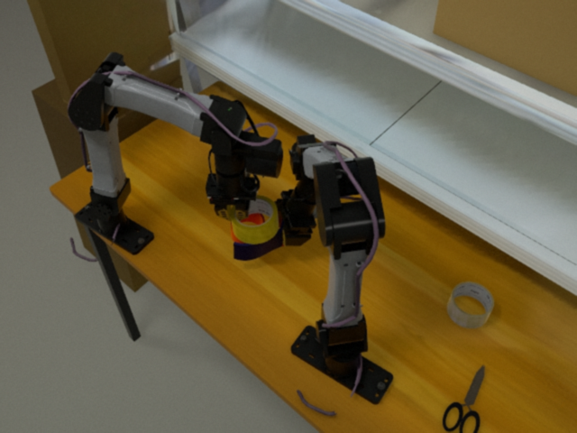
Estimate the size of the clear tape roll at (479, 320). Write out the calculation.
True size ≈ 9.6 cm
Edge pixels: (459, 325), (480, 284)
Size in the image = sqrt((480 - 459)^2 + (325 - 284)^2) = 46 px
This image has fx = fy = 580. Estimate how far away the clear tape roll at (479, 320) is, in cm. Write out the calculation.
Distance = focal length * true size / size in the image = 580 * 9.6 / 46 = 121.0 cm
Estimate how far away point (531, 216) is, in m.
1.184
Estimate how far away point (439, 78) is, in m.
1.006
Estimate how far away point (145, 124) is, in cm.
172.0
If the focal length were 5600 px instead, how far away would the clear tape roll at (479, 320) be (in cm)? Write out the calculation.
Distance = focal length * true size / size in the image = 5600 * 9.6 / 46 = 1168.7 cm
